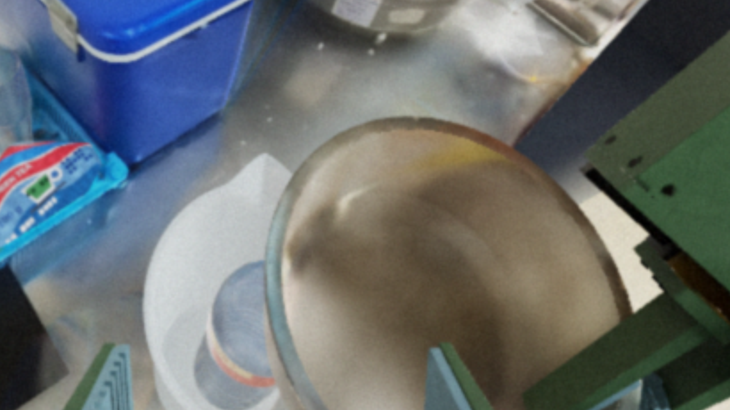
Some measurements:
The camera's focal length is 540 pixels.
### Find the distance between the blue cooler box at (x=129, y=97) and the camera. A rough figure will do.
0.55 meters.

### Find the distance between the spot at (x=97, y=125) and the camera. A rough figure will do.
0.62 meters.

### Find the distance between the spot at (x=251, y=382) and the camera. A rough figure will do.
0.45 meters.

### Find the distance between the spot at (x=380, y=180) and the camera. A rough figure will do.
0.30 meters.

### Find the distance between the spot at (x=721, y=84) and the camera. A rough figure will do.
0.19 meters.

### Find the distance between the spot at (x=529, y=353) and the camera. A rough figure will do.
0.30 meters.

